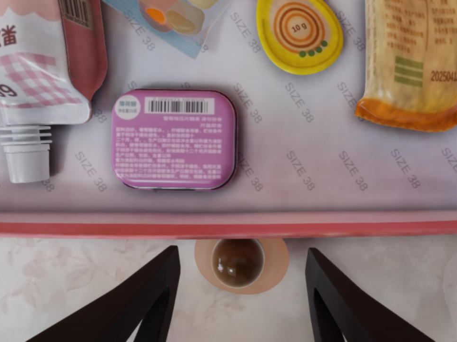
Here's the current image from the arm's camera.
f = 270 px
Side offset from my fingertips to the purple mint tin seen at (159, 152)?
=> My estimate is 0.04 metres to the left.
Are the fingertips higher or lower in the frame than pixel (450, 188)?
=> The fingertips are lower in the frame.
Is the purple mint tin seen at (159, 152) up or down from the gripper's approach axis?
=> For pointing at the purple mint tin seen at (159, 152), the required vertical shift in the tool frame is up.
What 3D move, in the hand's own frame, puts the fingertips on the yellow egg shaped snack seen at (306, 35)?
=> In the gripper's own frame, the offset from the fingertips to the yellow egg shaped snack seen at (306, 35) is 0.03 metres to the right, 0.08 metres up and 0.06 metres forward.
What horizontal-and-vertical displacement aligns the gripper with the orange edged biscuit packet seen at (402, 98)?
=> Translate 0.07 metres to the right and 0.06 metres up.
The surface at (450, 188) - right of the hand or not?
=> Yes.
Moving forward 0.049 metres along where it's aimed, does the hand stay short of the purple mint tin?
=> No.
